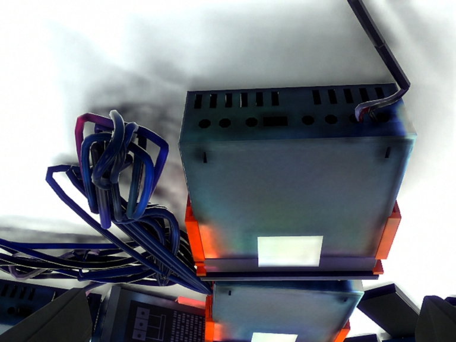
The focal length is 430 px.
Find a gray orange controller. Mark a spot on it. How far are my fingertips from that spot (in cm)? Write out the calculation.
Where the fingertips would meet: pixel (250, 310), depth ≈ 10.6 cm
Gray orange controller: pixel (330, 203), depth ≈ 15.0 cm
Ahead = object depth - fingertip depth = 15.0 - 10.6 = 4.4 cm
Right of the fingertips ≈ 3.0 cm
Down from the fingertips ≈ -2.3 cm
Distance = √(ahead² + right² + down²) = √(4.4² + 3.0² + (-2.3)²) = 5.8 cm
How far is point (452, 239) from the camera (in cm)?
21.7
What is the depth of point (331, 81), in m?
0.146
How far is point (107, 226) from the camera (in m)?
0.179
